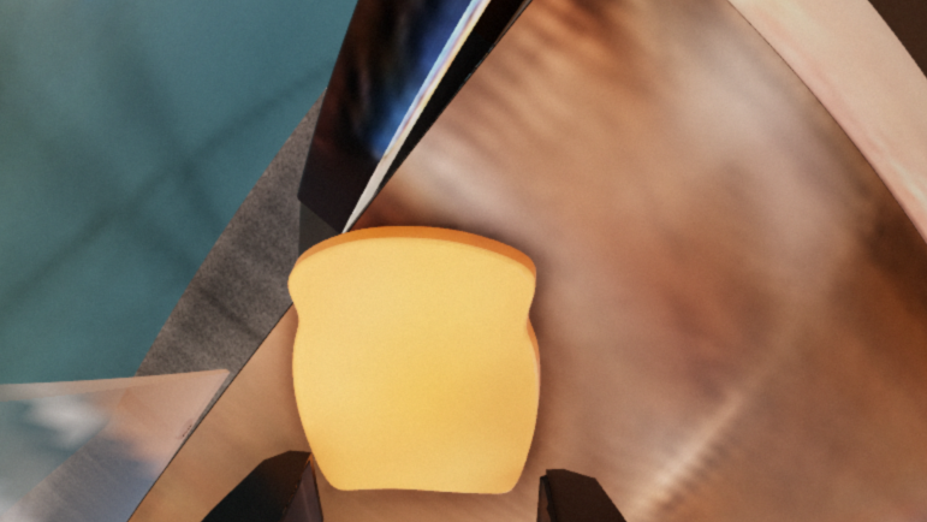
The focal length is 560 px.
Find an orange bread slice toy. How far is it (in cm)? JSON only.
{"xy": [414, 405], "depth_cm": 11.9}
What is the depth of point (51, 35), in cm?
22.8
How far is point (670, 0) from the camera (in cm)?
12.1
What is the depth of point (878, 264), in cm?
12.9
